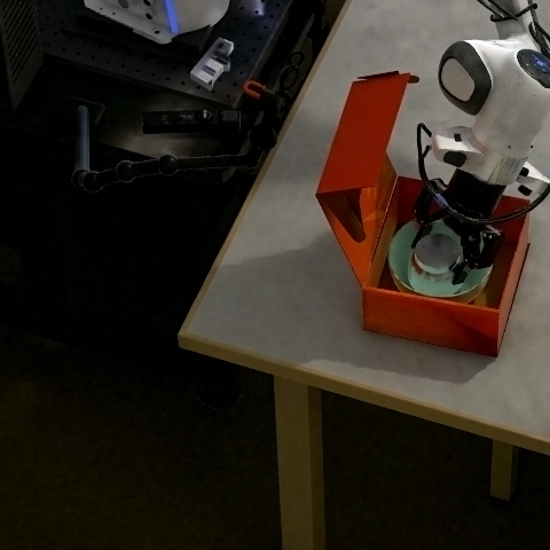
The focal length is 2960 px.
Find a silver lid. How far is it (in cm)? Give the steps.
Location: (435, 249)
Opposite edges: (415, 253), (459, 253)
Apparent size = 459 − 415 = 44 px
Physical size ≈ 6.3 cm
Depth = focal length × physical size ÷ apparent size = 2960 × 6.3 ÷ 44 = 423.8 cm
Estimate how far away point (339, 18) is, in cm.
459.5
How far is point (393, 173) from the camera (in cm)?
425.4
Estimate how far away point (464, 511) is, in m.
4.929
